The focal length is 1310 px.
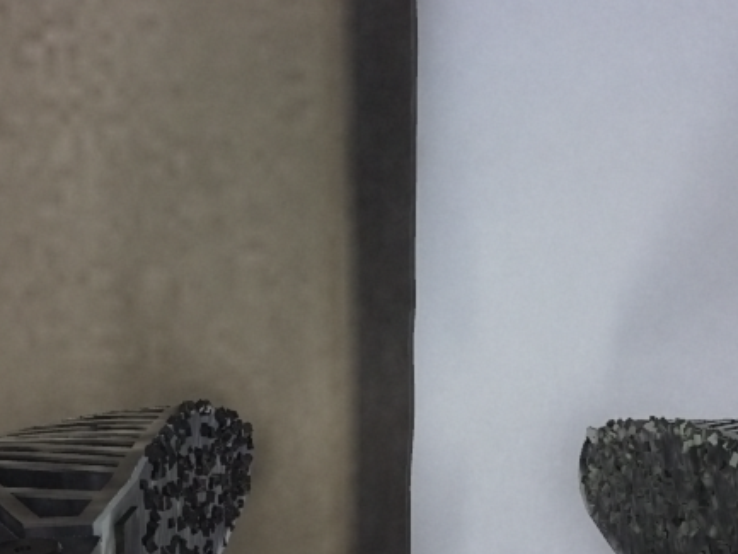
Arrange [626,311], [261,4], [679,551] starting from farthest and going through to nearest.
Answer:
[626,311] > [261,4] > [679,551]

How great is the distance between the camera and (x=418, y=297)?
0.17 meters

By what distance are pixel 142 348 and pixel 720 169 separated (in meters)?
0.08

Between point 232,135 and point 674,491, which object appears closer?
point 674,491

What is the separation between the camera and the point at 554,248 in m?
0.17

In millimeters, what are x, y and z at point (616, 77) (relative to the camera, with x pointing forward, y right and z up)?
(172, 32, 26)

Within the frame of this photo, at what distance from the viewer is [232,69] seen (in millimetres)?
155

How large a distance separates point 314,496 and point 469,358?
2.8cm

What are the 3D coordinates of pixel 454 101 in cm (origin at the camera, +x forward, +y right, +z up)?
(16.9, 1.1, 2.2)

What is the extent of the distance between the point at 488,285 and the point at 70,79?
6.0 centimetres

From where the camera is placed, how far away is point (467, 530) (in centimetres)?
17.8

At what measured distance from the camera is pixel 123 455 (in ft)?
0.36

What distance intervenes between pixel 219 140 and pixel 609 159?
5.3 centimetres

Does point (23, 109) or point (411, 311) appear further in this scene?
point (411, 311)

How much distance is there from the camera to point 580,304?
0.18 meters

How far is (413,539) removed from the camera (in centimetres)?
17.6

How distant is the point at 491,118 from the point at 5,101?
61 millimetres

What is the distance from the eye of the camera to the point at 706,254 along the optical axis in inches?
7.03

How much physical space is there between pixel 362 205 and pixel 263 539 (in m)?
0.04

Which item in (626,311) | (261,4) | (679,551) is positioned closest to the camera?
(679,551)

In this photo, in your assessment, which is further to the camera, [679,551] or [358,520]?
[358,520]

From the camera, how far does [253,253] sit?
158 millimetres

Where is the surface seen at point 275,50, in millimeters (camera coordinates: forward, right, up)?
(156, -11, 27)
